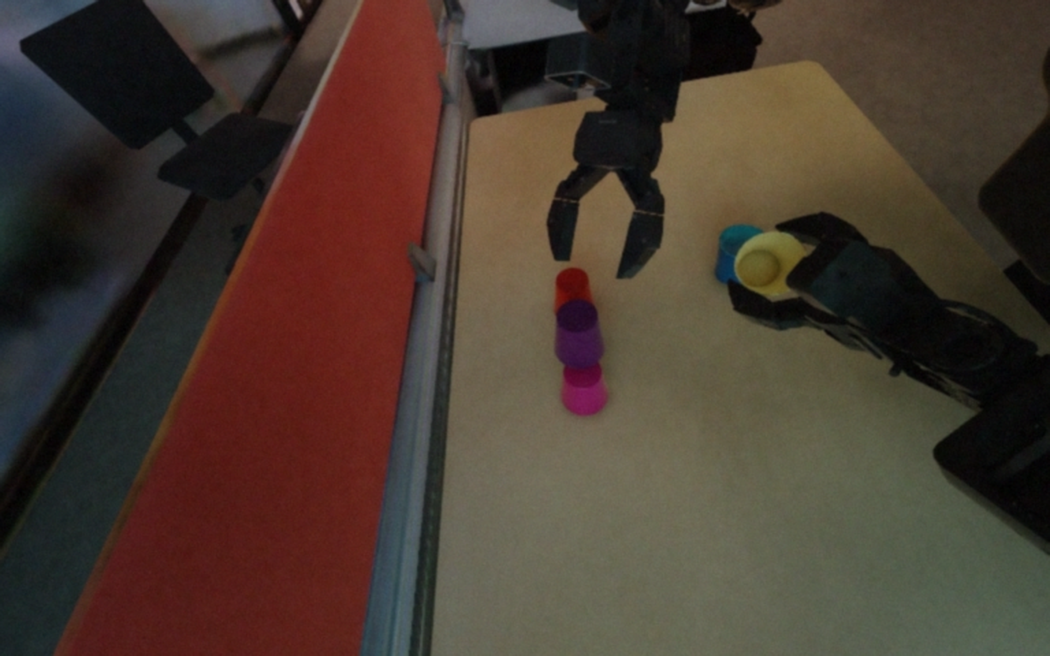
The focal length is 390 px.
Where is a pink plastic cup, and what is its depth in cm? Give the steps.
Position in the image: (581, 392)
Opposite edges: (560, 388), (608, 388)
Apparent size = 608 - 560 = 48 px
Actual size ≈ 7.3 cm
Depth = focal length × actual size / apparent size = 390 × 7.3 / 48 = 59.3 cm
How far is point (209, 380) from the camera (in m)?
0.294
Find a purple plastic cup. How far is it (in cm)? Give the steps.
Position in the image: (587, 347)
Opposite edges: (555, 334), (602, 334)
Apparent size = 602 - 555 = 47 px
Actual size ≈ 6.5 cm
Depth = focal length × actual size / apparent size = 390 × 6.5 / 47 = 53.9 cm
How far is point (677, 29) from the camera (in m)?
0.395
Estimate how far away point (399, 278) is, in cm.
65.0
